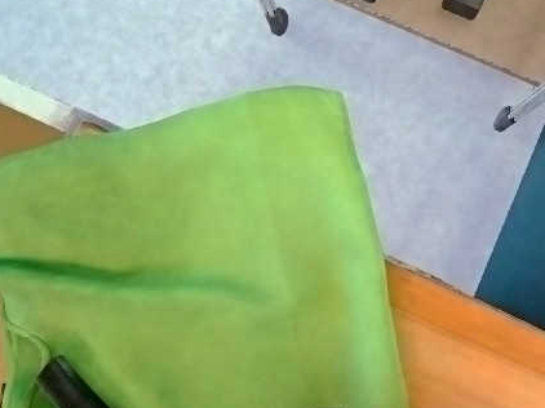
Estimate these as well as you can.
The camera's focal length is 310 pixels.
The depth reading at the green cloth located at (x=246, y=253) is 0.116 metres.
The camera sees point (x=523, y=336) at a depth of 0.093 metres.
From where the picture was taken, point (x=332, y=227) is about 0.108 metres away.
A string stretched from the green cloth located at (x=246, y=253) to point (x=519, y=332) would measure 0.106 metres.
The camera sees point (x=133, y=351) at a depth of 0.121 metres.
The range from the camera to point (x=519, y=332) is 0.093 metres.
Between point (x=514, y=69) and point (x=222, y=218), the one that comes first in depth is point (x=222, y=218).
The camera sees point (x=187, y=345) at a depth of 0.117 metres.
